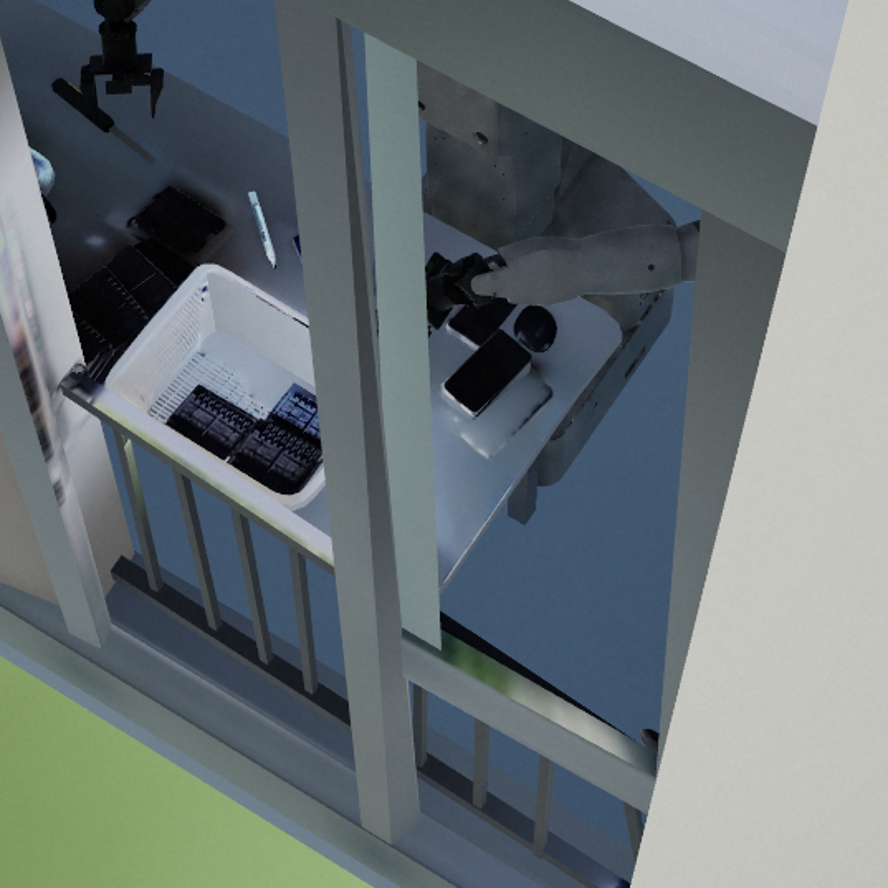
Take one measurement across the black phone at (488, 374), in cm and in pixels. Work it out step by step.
Physical span: about 8.3 cm
Edge pixels: (469, 355), (504, 389)
Apparent span = sqrt((504 - 469)^2 + (389 - 355)^2) = 49 px
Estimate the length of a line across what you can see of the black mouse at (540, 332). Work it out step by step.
Physical span: about 7.7 cm
Edge pixels: (520, 312), (552, 344)
Apparent span = sqrt((552 - 520)^2 + (344 - 312)^2) = 45 px
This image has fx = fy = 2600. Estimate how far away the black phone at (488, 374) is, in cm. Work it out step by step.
Depth = focal length * physical span / apparent span = 2600 * 8.3 / 49 = 440.4 cm
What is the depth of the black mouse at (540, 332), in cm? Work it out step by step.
Depth = focal length * physical span / apparent span = 2600 * 7.7 / 45 = 444.9 cm
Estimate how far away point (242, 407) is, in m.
4.26
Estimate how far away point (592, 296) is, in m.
4.86
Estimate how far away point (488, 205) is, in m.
4.46
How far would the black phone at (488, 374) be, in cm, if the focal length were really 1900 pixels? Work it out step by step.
Depth = focal length * physical span / apparent span = 1900 * 8.3 / 49 = 321.8 cm
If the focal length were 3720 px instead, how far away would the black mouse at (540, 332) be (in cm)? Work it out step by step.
Depth = focal length * physical span / apparent span = 3720 * 7.7 / 45 = 636.5 cm
